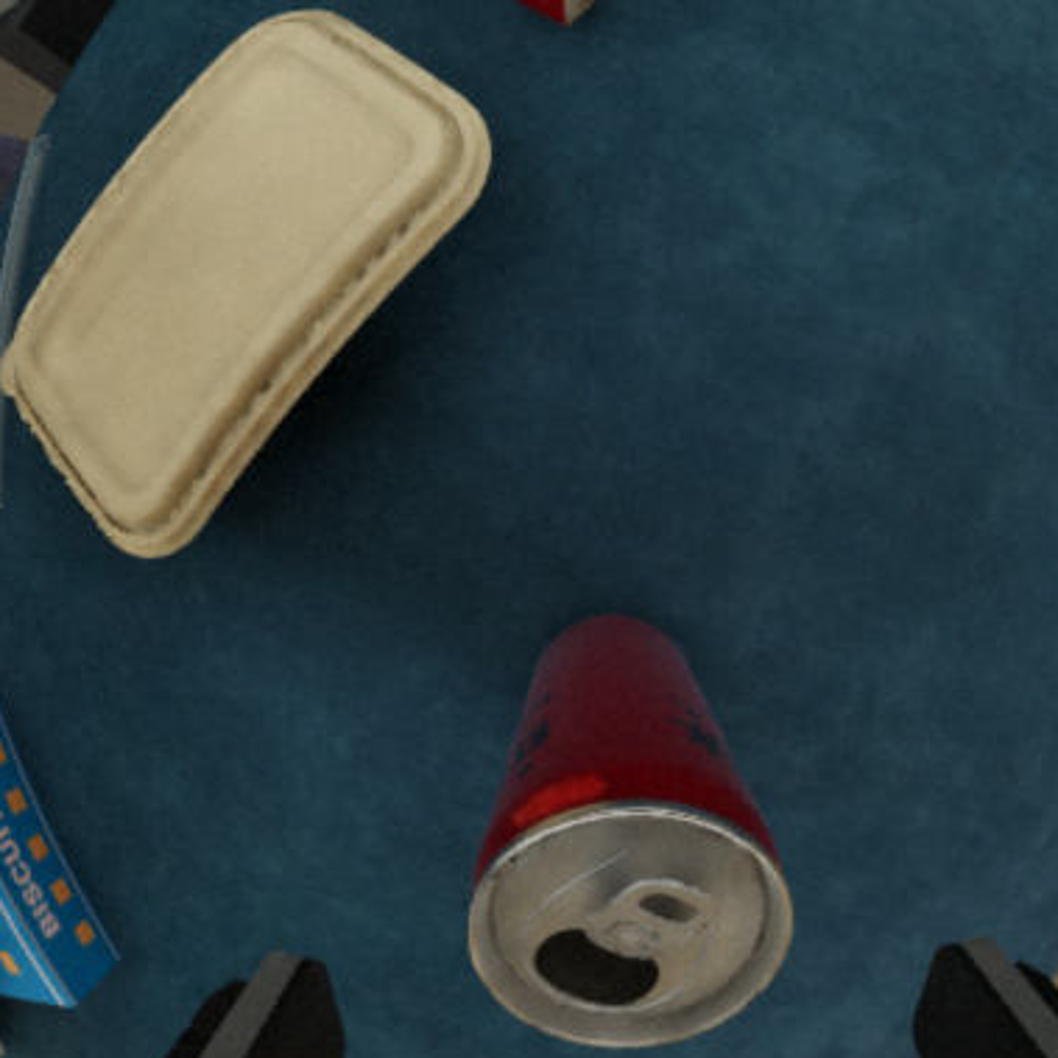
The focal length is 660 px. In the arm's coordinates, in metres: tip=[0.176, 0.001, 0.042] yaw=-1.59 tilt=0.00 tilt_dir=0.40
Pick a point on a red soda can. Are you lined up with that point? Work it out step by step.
Red soda can: pixel (637, 950)
Spot straight below the gripper: (629, 929)
Gap right in the picture ≈ 0.001 m
Gap up in the picture ≈ -0.007 m
Picture right, in the arm's axes = (cos(yaw), sin(yaw)) = (cos(-1.59), sin(-1.59)) = (-0.019, -1.000)
Picture up, in the arm's axes = (-sin(yaw), cos(yaw)) = (1.000, -0.019)
Move = gap right · picture right + gap up · picture up = 0.001 · (-0.019, -1.000) + (-0.007) · (1.000, -0.019) = (-0.007, -0.001) m
New position = tip + move = (0.176, 0.001) + (-0.007, -0.001) = (0.169, 0.000) m
Length of the move = √((-0.007)² + (-0.001)²) = 0.007 m
Lined up (within 0.02 m)? 0.007 < 0.02, so yes
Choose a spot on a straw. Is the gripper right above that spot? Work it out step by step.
Straw: pixel (29, 182)
Spot straight below the gripper: (629, 929)
Gap right in the picture ≈ -0.292 m
Gap up in the picture ≈ 0.232 m
Picture right, in the arm's axes = (cos(yaw), sin(yaw)) = (cos(-1.59), sin(-1.59)) = (-0.019, -1.000)
Picture up, in the arm's axes = (-sin(yaw), cos(yaw)) = (1.000, -0.019)
Move = gap right · picture right + gap up · picture up = -0.292 · (-0.019, -1.000) + 0.232 · (1.000, -0.019) = (0.238, 0.288) m
New position = tip + move = (0.176, 0.001) + (0.238, 0.288) = (0.414, 0.289) m
Length of the move = √(0.238² + 0.288²) = 0.374 m
Lined up (within 0.02 m)? 0.374 ≥ 0.02, so no
